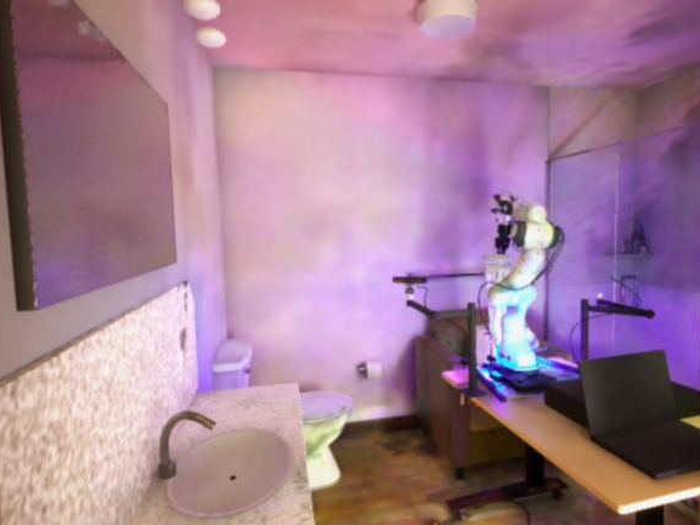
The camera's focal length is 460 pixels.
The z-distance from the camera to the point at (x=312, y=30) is eight feet.
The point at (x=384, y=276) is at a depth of ten feet.
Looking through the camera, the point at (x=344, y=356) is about ten feet away.
